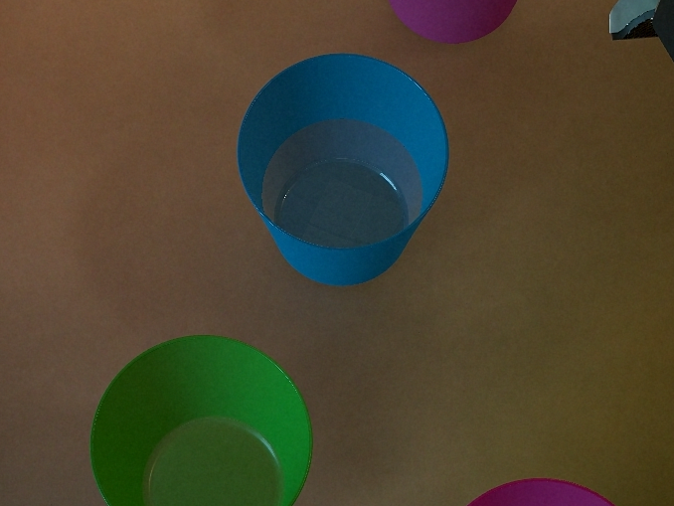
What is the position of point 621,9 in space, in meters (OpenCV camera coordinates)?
(0.089, -0.076, 0.600)

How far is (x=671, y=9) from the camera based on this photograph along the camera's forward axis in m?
0.483

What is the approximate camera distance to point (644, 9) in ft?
1.946

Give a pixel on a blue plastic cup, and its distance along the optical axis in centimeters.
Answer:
(344, 126), 76.3 centimeters

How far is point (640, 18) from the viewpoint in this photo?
0.595 m

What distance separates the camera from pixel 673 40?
19.29 inches

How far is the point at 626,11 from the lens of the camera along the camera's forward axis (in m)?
0.598

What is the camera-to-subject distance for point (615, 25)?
60.3 centimetres

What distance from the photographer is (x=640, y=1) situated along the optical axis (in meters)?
0.594

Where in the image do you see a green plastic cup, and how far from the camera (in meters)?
(153,468), 0.756 meters

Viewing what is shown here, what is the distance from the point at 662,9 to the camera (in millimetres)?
488

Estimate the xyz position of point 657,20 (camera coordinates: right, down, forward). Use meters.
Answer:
(0.083, -0.060, 0.494)
